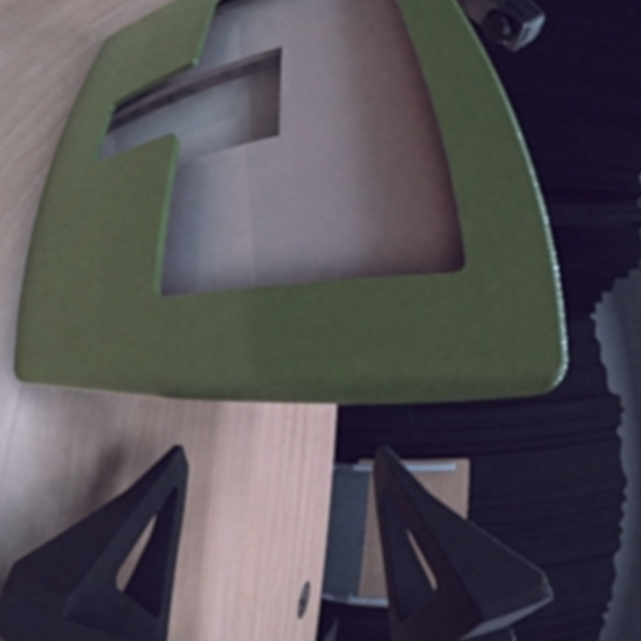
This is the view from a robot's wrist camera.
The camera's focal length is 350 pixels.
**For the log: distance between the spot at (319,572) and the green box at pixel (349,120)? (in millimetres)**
486 millimeters or so.

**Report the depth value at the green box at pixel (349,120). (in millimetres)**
61 millimeters.

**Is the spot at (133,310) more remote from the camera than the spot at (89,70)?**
no

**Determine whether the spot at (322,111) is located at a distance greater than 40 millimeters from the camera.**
yes

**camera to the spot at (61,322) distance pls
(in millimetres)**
About 65 millimeters from the camera.

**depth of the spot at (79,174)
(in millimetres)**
I'd estimate 73 millimeters.

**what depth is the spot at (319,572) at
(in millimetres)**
The spot at (319,572) sits about 375 millimeters away.

